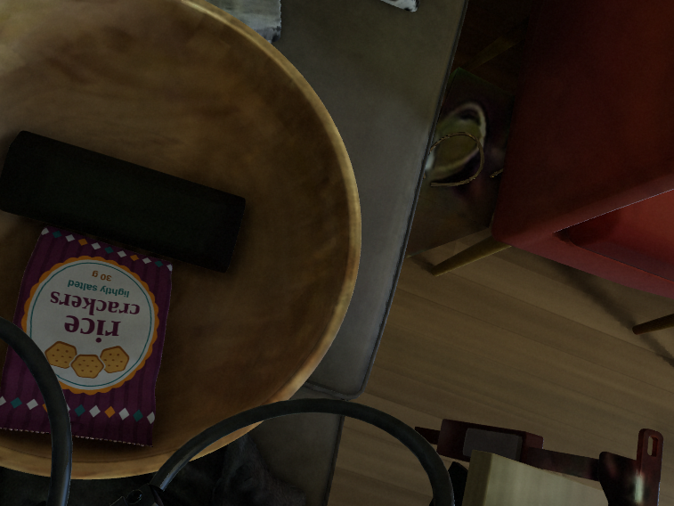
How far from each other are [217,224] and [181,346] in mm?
89

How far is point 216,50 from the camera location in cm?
35.0

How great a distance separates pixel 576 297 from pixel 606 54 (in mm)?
751

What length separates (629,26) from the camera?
88.0 centimetres

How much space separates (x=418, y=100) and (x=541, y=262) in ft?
2.525

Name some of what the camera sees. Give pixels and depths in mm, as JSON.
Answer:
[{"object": "black case", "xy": [65, 199], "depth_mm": 339}]

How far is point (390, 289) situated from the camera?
2.594ft

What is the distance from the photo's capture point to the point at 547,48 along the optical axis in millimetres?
1042

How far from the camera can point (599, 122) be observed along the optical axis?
871mm

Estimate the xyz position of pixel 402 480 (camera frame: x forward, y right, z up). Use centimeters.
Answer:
(122.7, 13.4, -49.0)

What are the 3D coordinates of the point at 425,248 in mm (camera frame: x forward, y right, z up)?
(1230, 179, 10)

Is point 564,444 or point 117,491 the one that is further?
point 564,444

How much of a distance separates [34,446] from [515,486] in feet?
1.163

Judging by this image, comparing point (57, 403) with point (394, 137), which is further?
point (394, 137)

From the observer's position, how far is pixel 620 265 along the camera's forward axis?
3.448 ft

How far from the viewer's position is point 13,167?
327mm

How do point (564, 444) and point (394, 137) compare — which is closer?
point (394, 137)

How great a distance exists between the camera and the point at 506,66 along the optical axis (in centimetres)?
157.0
